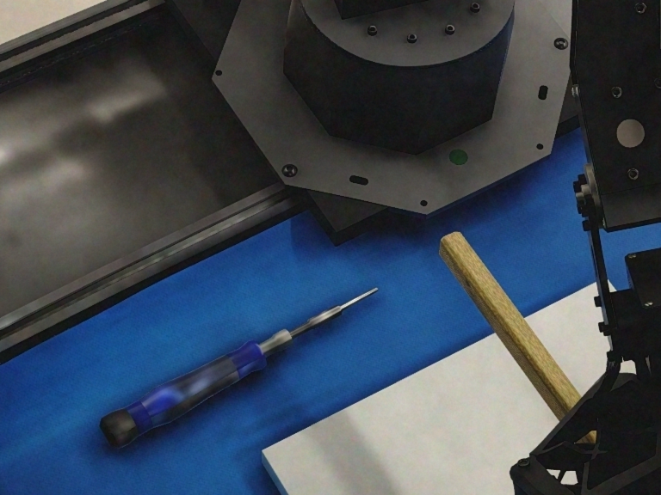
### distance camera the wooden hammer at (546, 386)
0.80 m

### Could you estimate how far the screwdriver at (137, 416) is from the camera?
0.89 m

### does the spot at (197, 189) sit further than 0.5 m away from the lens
Yes

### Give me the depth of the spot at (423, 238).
0.98 m

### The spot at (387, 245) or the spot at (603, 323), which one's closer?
The spot at (603, 323)

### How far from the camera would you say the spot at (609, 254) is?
0.98 m

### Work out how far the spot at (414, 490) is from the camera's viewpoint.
0.88 m

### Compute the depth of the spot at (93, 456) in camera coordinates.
0.90 m

